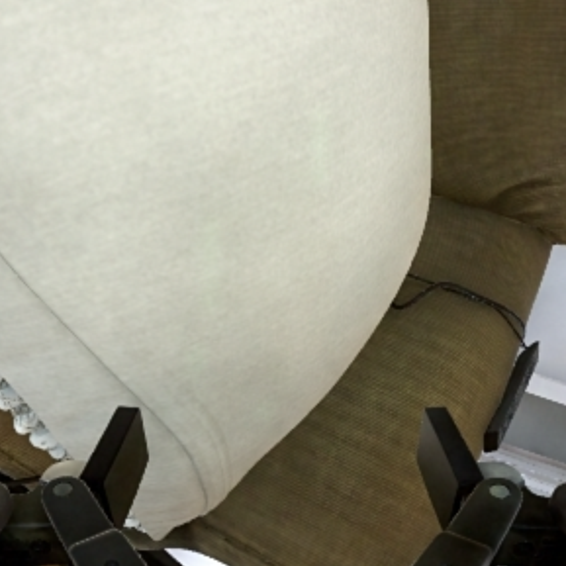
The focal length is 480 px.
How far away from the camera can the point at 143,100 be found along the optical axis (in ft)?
0.495

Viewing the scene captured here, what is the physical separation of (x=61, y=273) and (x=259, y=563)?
0.357 m

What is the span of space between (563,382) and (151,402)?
5.279ft

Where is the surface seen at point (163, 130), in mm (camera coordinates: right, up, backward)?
(-42, 53, -160)

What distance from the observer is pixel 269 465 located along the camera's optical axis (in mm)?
464

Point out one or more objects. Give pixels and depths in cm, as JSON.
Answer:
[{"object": "remote", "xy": [504, 416], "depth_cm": 54.4}]

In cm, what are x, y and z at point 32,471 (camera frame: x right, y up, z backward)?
(-17.7, -13.6, -29.6)

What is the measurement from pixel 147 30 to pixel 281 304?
146 millimetres

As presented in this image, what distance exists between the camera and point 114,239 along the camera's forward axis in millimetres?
172

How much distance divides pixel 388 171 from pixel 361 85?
6.4 cm

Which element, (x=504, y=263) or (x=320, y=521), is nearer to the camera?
(x=320, y=521)

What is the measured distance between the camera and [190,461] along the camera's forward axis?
25.3 centimetres

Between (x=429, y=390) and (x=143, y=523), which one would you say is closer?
(x=143, y=523)

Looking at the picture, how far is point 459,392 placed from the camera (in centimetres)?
51.9

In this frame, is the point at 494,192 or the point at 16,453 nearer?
the point at 16,453

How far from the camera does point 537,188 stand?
2.026 feet

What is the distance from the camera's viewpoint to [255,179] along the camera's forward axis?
0.194 meters

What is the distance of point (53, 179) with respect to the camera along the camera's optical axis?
0.148 m
